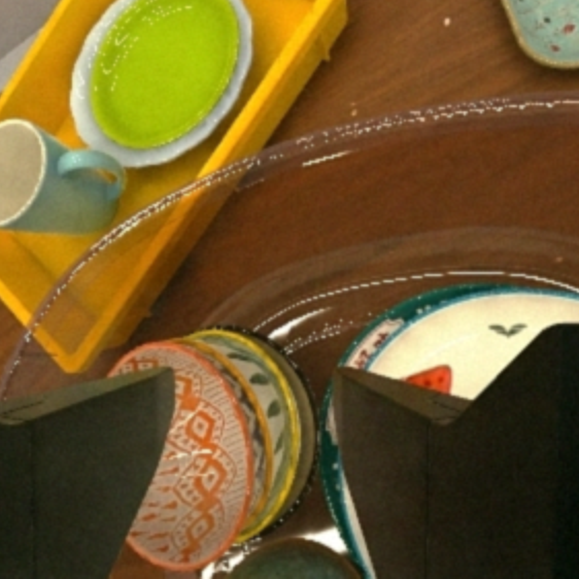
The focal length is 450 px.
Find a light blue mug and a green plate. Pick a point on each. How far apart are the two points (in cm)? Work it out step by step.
Light blue mug: pixel (7, 182), depth ≈ 38.0 cm
Green plate: pixel (163, 99), depth ≈ 39.2 cm
Offset in the image plane ≈ 14.9 cm
Depth offset = 39.2 - 38.0 = 1.2 cm
Total distance = √(offset in the image plane² + depth offset²) = √(14.9² + 1.2²) = 14.9 cm
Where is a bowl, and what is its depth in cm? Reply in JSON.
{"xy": [252, 376], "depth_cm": 24.7}
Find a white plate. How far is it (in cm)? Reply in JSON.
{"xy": [77, 106], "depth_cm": 41.1}
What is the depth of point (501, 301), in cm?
24.9
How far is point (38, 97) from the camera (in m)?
0.433
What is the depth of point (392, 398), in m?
0.064
